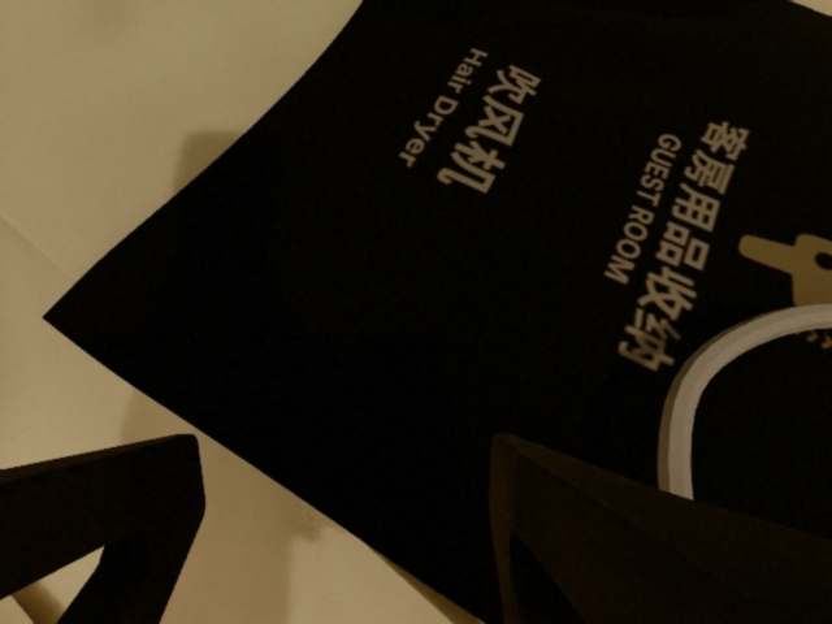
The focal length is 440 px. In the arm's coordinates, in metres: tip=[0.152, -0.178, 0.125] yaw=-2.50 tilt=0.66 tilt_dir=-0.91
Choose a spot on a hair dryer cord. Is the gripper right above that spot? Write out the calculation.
Hair dryer cord: at (716, 347)
Where the gripper would land: (372, 485)
Error right in the picture ≈ 0.076 m
Error up in the picture ≈ 0.027 m
Picture right, in the arm's axes = (cos(yaw), sin(yaw)) = (cos(-2.50), sin(-2.50)) = (-0.801, -0.598)
Picture up, in the arm's axes = (-sin(yaw), cos(yaw)) = (0.598, -0.801)
Move = error right × picture right + error up × picture up = 0.076 × (-0.801, -0.598) + 0.027 × (0.598, -0.801) = (-0.045, -0.067) m
New position = tip + move = (0.152, -0.178) + (-0.045, -0.067) = (0.107, -0.245) m
Distance to move = √((-0.045)² + (-0.067)²) = 0.081 m
Lined up (within 0.02 m)? 0.081 ≥ 0.02, so no
